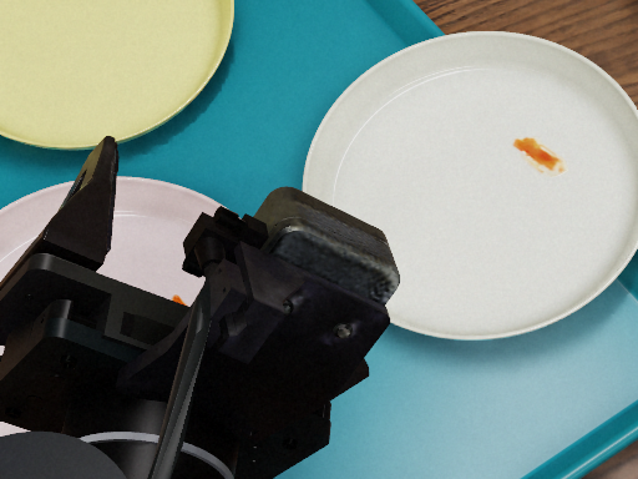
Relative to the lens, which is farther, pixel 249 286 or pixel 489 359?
pixel 489 359

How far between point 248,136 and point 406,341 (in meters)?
0.160

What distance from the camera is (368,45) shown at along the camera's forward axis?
706 mm

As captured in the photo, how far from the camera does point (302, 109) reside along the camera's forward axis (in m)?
0.685

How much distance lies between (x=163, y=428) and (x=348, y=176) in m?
0.375

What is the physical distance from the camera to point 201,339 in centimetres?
29.6

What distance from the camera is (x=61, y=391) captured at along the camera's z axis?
14.50 inches

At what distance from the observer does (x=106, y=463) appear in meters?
0.268

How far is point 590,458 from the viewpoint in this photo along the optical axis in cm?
54.6

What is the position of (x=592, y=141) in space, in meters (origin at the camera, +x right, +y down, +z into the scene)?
(0.147, -0.053, 0.631)

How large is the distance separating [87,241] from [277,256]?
0.223 ft

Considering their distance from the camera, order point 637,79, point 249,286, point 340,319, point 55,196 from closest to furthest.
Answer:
1. point 249,286
2. point 340,319
3. point 55,196
4. point 637,79

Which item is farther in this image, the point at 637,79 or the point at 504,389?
the point at 637,79

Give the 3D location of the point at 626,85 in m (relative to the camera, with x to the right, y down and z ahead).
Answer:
(0.179, -0.090, 0.682)

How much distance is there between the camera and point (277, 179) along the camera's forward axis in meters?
0.660

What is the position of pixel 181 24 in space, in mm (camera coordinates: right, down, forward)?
(-84, -131, 711)

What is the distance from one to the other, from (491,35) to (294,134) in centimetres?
12.4

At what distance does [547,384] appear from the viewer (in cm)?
58.4

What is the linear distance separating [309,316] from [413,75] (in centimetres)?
35.9

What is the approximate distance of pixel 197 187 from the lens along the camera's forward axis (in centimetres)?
66.1

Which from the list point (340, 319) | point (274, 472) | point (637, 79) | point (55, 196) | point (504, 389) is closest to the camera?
point (340, 319)

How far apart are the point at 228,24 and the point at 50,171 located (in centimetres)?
13.5

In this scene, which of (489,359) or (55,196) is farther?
(55,196)
